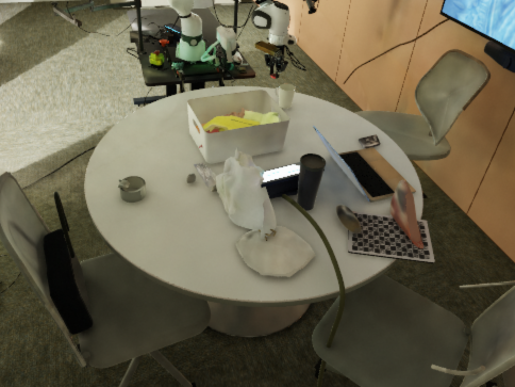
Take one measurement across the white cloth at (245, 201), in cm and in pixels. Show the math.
True size ≈ 29.2 cm
Edge pixels: (234, 156), (253, 230)
Size in pixels = √((253 - 234)² + (230 - 156)²) = 76 px
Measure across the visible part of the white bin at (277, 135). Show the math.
True size ≈ 45.4 cm
Edge pixels: (189, 133), (290, 119)
Size in pixels = √((290 - 189)² + (133 - 119)²) = 102 px
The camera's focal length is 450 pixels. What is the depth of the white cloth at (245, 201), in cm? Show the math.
Depth = focal length × true size / size in pixels = 450 × 29.2 / 76 = 172.9 cm
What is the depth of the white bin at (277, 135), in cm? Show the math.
Depth = focal length × true size / size in pixels = 450 × 45.4 / 102 = 200.3 cm
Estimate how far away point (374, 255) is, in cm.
153.2
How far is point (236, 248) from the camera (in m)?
1.522
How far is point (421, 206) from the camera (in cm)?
176.2
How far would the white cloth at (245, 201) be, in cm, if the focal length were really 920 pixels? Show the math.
Depth = focal length × true size / size in pixels = 920 × 29.2 / 76 = 353.5 cm
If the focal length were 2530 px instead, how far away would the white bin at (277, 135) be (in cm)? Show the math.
Depth = focal length × true size / size in pixels = 2530 × 45.4 / 102 = 1126.1 cm
